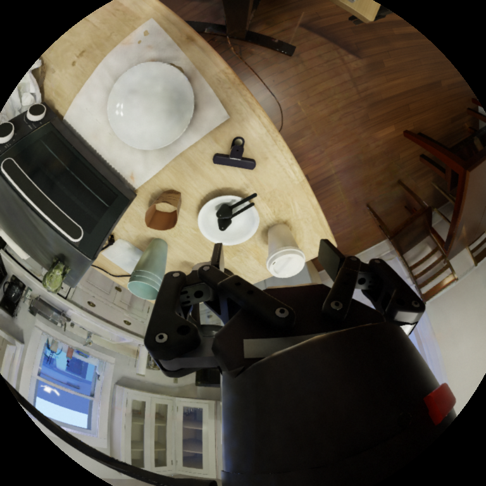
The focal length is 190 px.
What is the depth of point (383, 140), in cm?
103.8
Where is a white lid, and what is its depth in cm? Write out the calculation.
Pixel: (283, 258)
Edges: (266, 267), (305, 257)
Size in the image = √((305 − 266)² + (267 − 257)²) = 40 px
Physical size ≈ 9.0 cm
Depth = focal length × physical size / size in the image = 190 × 9.0 / 40 = 42.8 cm
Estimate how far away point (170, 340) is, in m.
0.07
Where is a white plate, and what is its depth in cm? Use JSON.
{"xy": [162, 100], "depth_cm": 24.9}
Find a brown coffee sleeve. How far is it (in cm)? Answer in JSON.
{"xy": [171, 195], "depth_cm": 37.5}
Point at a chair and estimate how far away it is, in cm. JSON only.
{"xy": [407, 232], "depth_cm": 111.3}
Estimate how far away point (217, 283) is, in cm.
10.0
